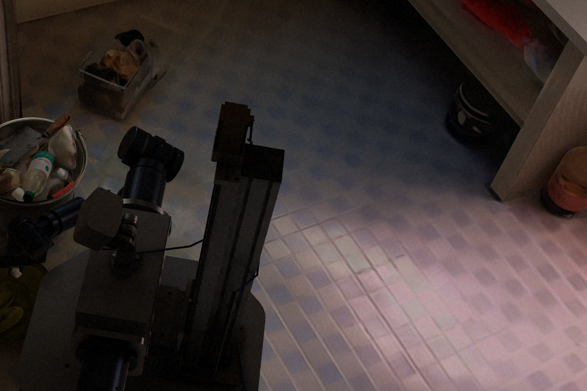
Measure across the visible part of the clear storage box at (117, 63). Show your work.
True size ~ 30.9 cm
Endpoints: (97, 112), (131, 33)
Size in pixels = sqrt((131 - 97)**2 + (112 - 33)**2) = 86 px
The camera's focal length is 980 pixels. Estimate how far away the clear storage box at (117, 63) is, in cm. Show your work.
Depth = focal length * true size / size in pixels = 980 * 30.9 / 86 = 352.1 cm
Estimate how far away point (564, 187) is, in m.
3.40
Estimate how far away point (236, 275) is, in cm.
214.3
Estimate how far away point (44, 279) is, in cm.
256.5
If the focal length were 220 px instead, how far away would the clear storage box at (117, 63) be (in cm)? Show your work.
Depth = focal length * true size / size in pixels = 220 * 30.9 / 86 = 79.0 cm
